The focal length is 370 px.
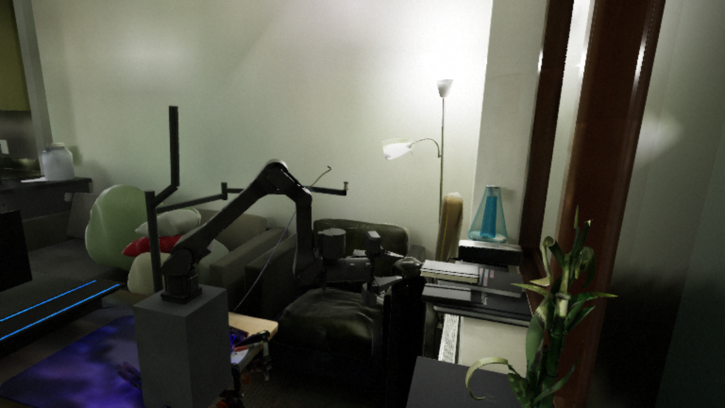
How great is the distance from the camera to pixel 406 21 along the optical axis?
2.20 metres

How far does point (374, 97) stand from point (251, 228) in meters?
1.21

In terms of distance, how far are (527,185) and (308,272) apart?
704 millimetres

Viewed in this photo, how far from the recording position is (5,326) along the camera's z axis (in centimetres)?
101.0

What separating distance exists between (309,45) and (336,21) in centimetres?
23.1

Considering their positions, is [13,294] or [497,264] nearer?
[497,264]

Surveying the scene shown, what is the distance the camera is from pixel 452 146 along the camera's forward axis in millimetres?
2277

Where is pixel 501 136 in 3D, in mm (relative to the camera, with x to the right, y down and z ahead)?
(435, -211, 1162)

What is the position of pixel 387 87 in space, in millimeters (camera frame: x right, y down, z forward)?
(155, -724, 2311)

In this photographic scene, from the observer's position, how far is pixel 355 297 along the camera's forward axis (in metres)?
2.27

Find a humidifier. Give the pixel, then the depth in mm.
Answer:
(483, 229), 1129 mm

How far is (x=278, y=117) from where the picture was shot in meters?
2.56

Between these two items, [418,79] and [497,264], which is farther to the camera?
[418,79]

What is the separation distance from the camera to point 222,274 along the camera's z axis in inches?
79.81

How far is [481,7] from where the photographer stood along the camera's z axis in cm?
207.7

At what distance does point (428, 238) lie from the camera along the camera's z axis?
2.44 meters

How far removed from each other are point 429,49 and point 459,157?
0.66m

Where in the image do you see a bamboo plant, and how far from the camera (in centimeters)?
(576, 263), 38.1 centimeters

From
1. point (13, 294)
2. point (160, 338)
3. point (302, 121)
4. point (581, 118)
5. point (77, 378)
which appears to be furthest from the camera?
point (302, 121)

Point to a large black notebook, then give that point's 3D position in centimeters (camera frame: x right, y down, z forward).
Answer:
(485,311), at (26.5, 23.1, 80.1)
